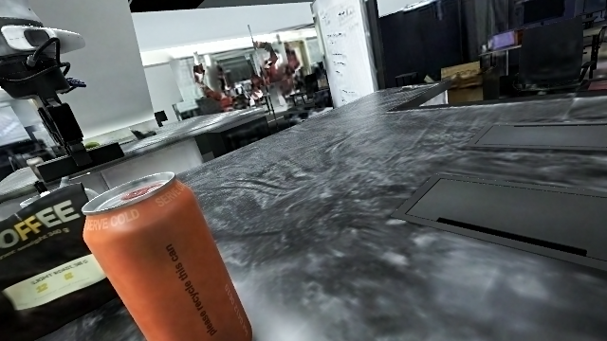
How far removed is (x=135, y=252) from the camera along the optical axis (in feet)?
0.495

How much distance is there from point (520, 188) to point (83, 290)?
534 millimetres

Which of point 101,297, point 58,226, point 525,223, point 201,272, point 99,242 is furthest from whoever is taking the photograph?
point 101,297

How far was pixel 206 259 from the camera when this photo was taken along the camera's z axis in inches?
7.11

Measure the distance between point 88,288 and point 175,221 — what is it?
0.827 ft

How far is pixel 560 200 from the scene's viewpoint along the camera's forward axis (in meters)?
0.295

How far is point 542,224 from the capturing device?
26.9 centimetres

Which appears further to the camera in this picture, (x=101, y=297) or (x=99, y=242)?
(x=101, y=297)

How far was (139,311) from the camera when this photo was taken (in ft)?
0.542

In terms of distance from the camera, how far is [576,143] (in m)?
0.401

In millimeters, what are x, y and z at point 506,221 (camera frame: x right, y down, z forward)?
(216, 54, 285)

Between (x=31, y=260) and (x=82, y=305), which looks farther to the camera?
(x=82, y=305)

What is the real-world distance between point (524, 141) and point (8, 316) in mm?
730

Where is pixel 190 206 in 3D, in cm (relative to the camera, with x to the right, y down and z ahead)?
(-7.3, 2.4, 17.4)

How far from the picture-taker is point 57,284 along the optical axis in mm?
301

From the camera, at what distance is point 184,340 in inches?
6.87

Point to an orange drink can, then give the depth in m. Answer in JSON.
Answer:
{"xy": [177, 293], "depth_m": 0.166}

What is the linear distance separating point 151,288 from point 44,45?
41.1 centimetres
